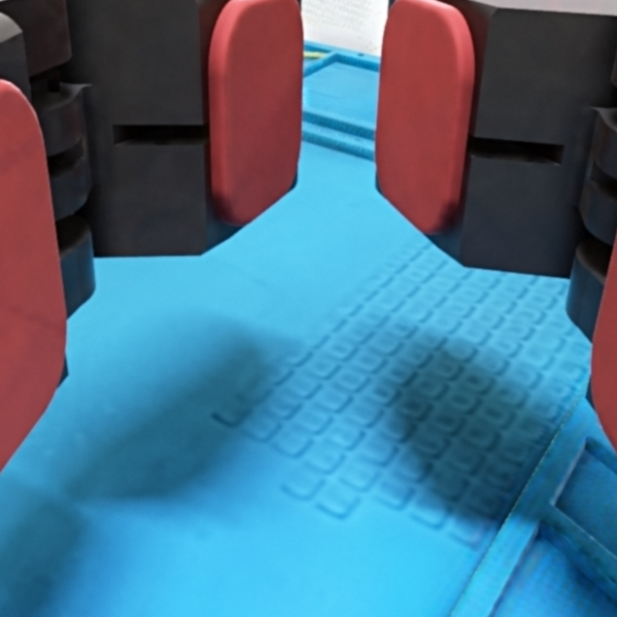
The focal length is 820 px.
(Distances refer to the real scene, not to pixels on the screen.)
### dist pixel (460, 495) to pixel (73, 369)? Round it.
It comes to 4 inches.

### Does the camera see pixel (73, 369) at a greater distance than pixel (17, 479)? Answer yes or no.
yes

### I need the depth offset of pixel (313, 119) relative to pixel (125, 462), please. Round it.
Approximately 6 inches.

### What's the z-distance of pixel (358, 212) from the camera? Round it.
Maybe 10 inches.

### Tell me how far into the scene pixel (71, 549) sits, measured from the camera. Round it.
Approximately 6 inches.

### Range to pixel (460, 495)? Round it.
Around 7 inches.

